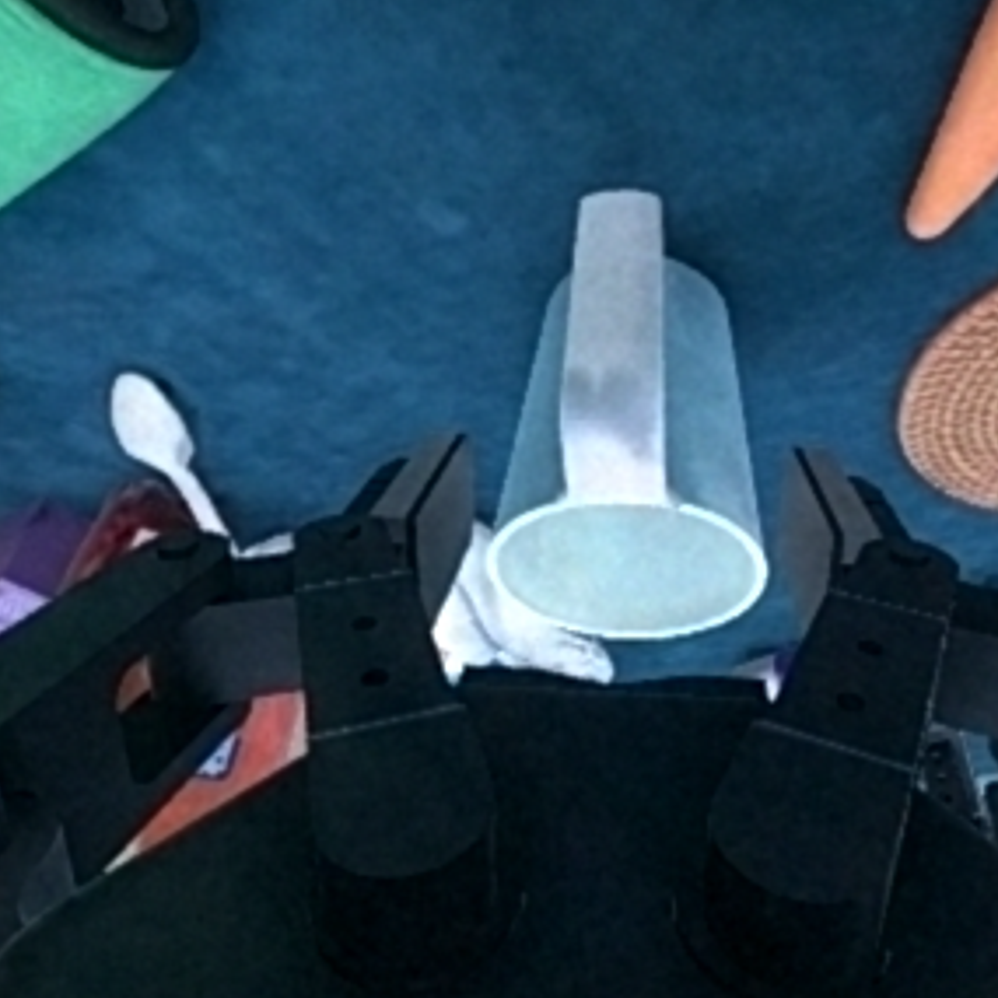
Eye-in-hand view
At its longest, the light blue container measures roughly 12.1 cm.
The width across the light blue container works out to 6.6 cm.
